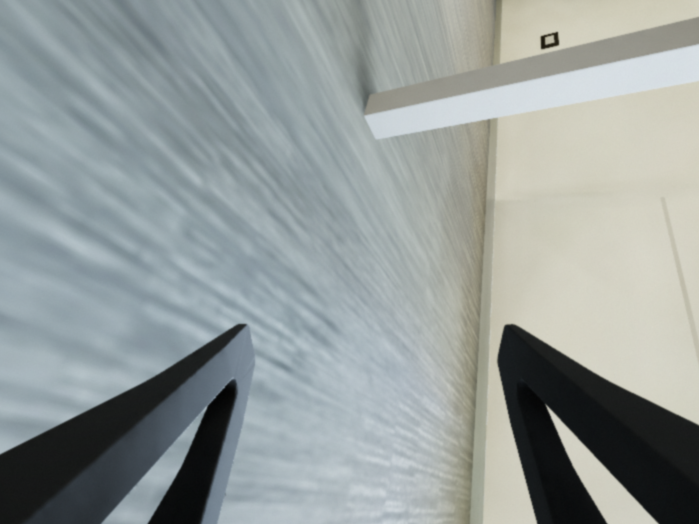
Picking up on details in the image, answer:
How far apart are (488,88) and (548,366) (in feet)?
1.638

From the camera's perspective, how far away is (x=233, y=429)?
3.86 inches

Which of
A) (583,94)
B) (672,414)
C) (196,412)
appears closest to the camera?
(672,414)

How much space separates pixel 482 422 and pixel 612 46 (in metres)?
1.125

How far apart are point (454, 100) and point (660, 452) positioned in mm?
535

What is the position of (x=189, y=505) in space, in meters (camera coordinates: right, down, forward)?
(-0.033, 0.051, 0.085)

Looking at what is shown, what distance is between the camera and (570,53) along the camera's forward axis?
45.4cm

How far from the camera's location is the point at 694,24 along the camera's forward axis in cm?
39.6

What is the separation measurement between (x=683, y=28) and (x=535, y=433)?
0.544 meters

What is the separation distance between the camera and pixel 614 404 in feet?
0.202

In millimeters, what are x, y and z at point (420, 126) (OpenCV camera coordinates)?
(109, -204, 565)

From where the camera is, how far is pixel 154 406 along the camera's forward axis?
0.066m

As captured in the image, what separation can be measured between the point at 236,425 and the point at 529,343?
7.5 cm

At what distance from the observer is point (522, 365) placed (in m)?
0.091

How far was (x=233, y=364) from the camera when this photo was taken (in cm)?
9.7

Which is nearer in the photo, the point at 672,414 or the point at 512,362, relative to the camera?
the point at 672,414

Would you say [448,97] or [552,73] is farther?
[448,97]

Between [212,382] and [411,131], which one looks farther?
[411,131]

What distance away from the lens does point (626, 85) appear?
1.435 ft

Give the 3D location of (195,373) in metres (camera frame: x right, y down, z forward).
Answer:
(-0.030, 0.022, 0.078)

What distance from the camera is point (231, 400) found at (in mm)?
98

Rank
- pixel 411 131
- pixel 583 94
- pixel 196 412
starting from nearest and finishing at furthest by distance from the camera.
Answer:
1. pixel 196 412
2. pixel 583 94
3. pixel 411 131
